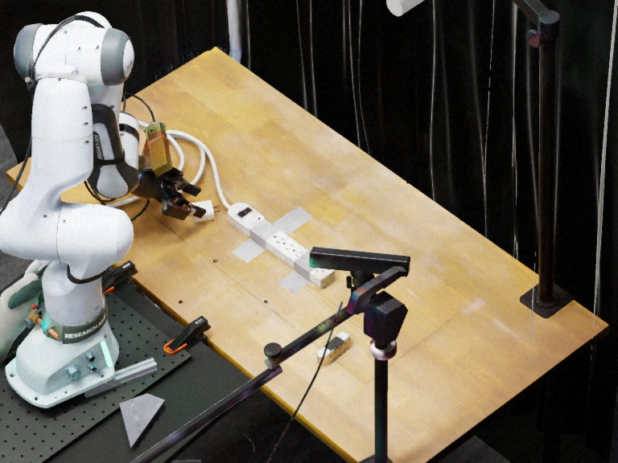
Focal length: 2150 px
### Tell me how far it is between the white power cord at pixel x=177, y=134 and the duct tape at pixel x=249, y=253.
About 38 centimetres.

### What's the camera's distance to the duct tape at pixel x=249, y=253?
About 444 centimetres.

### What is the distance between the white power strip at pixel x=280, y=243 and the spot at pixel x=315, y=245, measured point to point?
About 8 centimetres.

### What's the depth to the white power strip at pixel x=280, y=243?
About 442 centimetres.

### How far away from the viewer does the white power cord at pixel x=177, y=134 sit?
About 467 centimetres.

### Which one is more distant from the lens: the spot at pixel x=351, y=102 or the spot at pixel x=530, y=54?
The spot at pixel x=351, y=102.

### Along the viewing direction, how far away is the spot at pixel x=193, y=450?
About 504 centimetres.

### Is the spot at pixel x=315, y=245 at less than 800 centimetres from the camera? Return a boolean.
True

